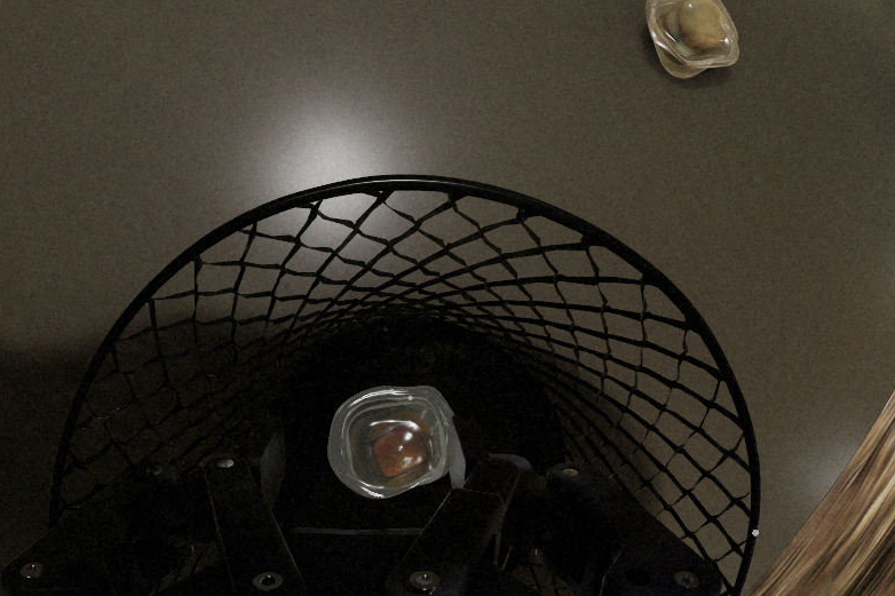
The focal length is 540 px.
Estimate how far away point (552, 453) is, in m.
0.208
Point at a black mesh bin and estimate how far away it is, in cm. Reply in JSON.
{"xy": [346, 363], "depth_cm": 20.3}
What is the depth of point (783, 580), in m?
1.154
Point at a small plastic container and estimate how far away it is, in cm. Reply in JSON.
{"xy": [378, 436], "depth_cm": 17.7}
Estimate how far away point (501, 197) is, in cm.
9.3
